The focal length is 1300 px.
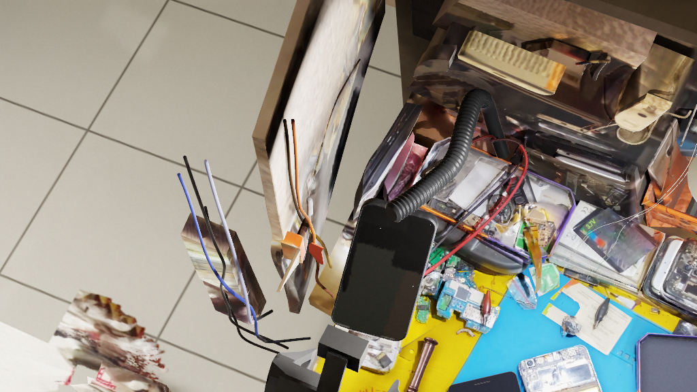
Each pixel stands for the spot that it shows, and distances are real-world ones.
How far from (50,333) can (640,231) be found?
3.764 ft

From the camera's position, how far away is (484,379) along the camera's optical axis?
1415 millimetres

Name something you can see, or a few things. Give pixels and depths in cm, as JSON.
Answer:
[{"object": "brown screwdriver", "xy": [423, 355], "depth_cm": 142.3}, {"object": "black phone", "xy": [392, 261], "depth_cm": 132.3}, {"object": "cream card", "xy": [604, 329], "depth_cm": 143.0}, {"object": "parts tray", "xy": [550, 197], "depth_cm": 144.2}]

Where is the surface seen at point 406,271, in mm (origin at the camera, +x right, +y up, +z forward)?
(59, -77, 1325)

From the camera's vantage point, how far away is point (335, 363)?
47.43 inches

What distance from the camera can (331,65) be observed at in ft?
4.346

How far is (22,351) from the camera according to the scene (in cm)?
219.6

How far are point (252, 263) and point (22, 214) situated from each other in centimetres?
42.7

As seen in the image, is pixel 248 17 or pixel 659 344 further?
pixel 248 17

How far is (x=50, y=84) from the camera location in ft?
7.895

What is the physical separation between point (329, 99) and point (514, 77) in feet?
0.685

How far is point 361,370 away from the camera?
1436 mm

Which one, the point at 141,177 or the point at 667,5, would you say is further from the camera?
the point at 141,177

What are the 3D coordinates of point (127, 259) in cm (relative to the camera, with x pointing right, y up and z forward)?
(-38.3, -11.0, 225.0)

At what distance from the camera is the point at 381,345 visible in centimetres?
143.1

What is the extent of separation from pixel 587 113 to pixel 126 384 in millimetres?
1000

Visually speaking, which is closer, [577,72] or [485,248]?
[577,72]

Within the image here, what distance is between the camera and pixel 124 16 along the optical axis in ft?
8.053
